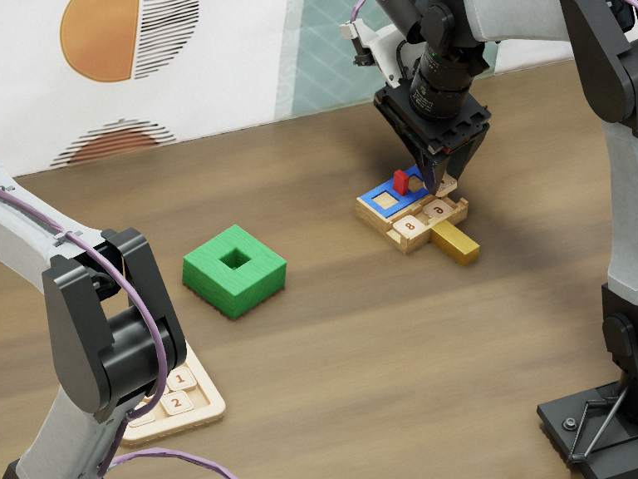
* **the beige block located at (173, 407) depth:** 2.94 m
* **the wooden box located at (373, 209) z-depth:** 3.15 m
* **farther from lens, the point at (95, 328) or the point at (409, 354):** the point at (409, 354)
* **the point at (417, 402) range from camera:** 2.99 m
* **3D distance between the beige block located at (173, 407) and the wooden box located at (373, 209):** 0.35 m
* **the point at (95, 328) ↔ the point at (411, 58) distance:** 0.79 m
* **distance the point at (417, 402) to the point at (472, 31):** 0.37 m
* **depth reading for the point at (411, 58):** 3.12 m
